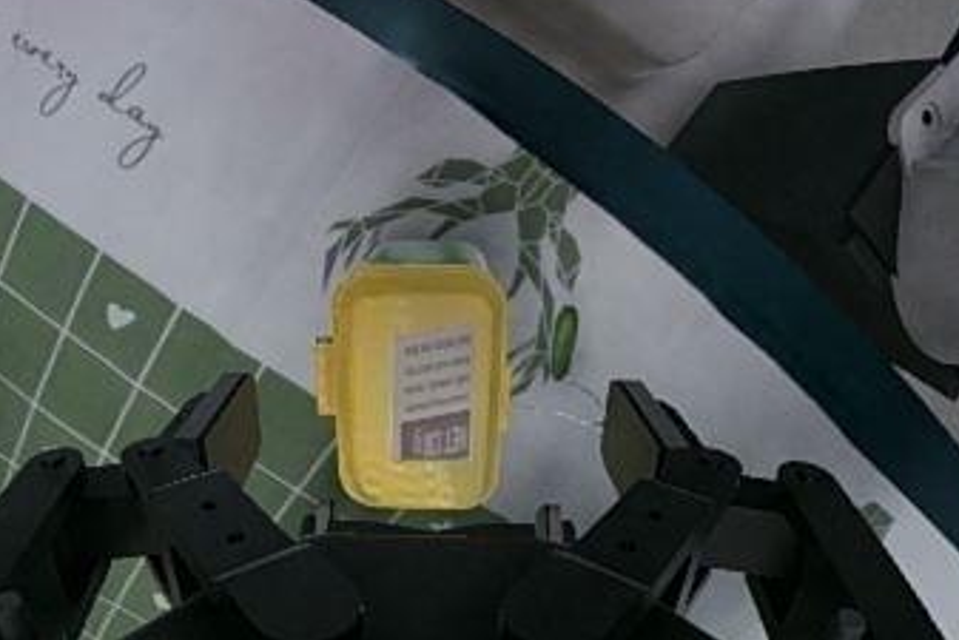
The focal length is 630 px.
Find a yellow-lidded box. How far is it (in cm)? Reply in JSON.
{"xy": [399, 425], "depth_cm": 20.9}
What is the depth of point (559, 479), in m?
0.296
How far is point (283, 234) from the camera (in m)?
0.261
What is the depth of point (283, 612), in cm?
6.1
